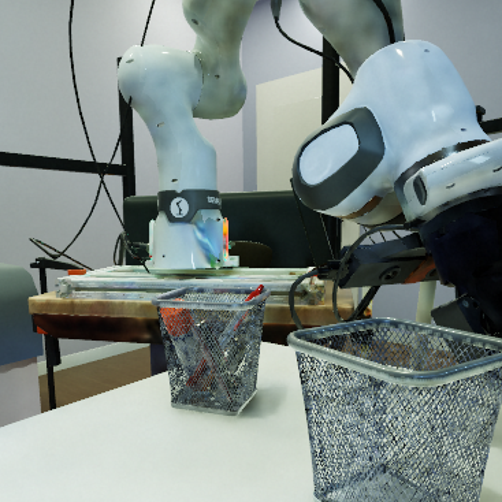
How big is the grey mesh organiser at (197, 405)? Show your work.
Physical size: about 13.6 cm
Opposite edges: (194, 411), (212, 285)
Apparent size = sqrt((212 - 194)^2 + (411 - 285)^2) = 127 px
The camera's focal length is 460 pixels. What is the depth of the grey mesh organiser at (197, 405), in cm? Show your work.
Depth = focal length * physical size / apparent size = 460 * 13.6 / 127 = 49.3 cm
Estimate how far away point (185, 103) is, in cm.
79.1
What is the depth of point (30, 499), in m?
0.306
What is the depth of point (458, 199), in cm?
37.7
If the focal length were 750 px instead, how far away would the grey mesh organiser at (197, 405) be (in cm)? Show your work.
Depth = focal length * physical size / apparent size = 750 * 13.6 / 127 = 80.3 cm
